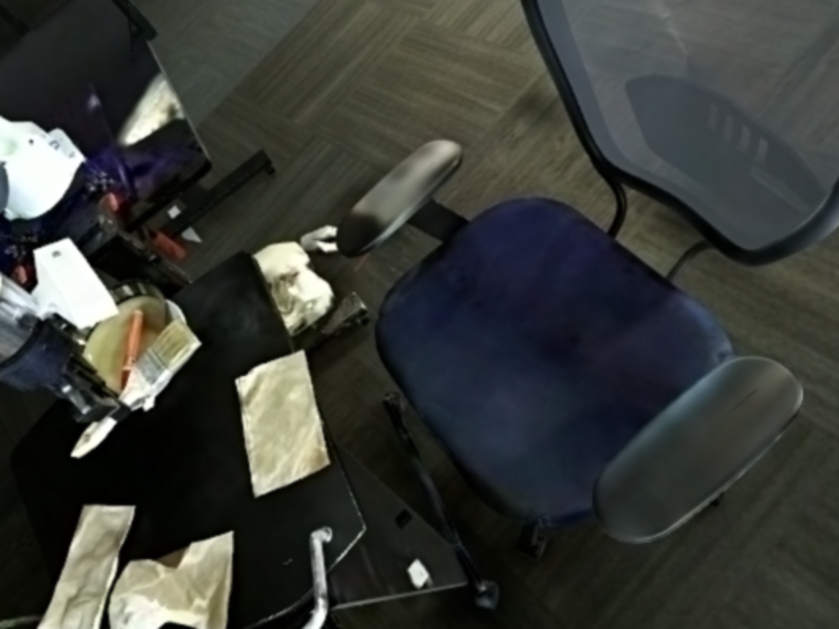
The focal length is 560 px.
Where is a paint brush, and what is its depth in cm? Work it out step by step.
Pixel: (158, 365)
Edge pixels: (128, 404), (187, 328)
Size in the image = √((187 − 128)² + (404 − 328)²) = 96 px
Physical size ≈ 11.7 cm
Depth = focal length × physical size / size in the image = 560 × 11.7 / 96 = 68.2 cm
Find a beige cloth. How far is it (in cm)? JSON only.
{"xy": [184, 574], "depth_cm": 66.6}
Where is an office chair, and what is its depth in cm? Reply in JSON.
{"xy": [710, 49], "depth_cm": 62.6}
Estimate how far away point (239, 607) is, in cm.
63.2
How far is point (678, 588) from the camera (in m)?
1.071
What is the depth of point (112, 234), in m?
0.938
